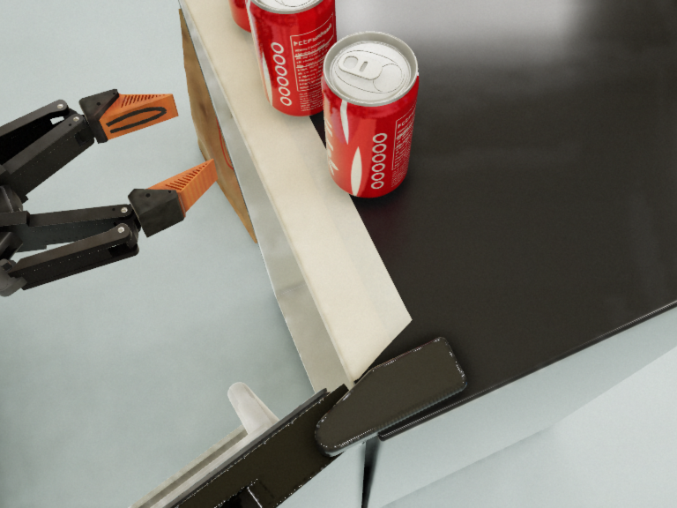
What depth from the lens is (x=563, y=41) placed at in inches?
18.82

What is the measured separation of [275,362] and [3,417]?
1.707ft

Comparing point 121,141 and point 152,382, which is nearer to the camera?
point 152,382

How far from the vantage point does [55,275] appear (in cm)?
44.8

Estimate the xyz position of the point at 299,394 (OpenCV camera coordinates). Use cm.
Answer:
(-7.5, 27.0, 117.7)

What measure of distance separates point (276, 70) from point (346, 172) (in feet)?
0.277

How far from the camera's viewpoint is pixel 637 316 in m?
0.378

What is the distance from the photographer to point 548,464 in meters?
1.106

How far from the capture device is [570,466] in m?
1.103

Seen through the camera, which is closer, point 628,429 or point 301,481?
point 301,481

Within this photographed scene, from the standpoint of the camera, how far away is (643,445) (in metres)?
1.115

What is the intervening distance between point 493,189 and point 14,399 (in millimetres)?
1109

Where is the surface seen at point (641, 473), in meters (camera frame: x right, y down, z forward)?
(0.549, 0.397, 1.094)

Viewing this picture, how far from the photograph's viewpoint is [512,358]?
14.51 inches

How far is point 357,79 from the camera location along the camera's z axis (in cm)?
34.0

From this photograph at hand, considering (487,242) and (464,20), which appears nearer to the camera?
(487,242)

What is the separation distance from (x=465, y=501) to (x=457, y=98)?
2.791 feet
